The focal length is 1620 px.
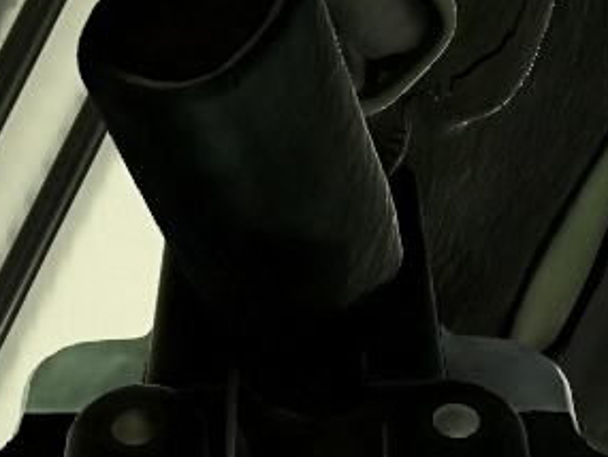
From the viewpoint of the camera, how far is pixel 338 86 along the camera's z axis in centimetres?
13.6

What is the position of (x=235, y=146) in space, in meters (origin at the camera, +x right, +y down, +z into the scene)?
(-0.005, -0.007, 0.130)

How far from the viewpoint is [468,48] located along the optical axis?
0.166 meters

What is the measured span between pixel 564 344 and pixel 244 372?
0.071 m

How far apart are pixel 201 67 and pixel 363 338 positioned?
32 mm

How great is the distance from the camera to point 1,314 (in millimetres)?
417

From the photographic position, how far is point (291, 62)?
12.9cm

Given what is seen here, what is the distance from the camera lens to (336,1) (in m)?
0.152

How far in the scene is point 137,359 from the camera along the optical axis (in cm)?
15.3

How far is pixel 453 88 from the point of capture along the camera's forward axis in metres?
0.170

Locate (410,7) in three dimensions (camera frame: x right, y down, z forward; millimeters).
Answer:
(10, -21, 157)

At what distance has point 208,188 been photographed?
13.4cm

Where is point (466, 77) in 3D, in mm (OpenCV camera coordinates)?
(17, -16, 169)

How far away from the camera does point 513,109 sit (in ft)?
0.647
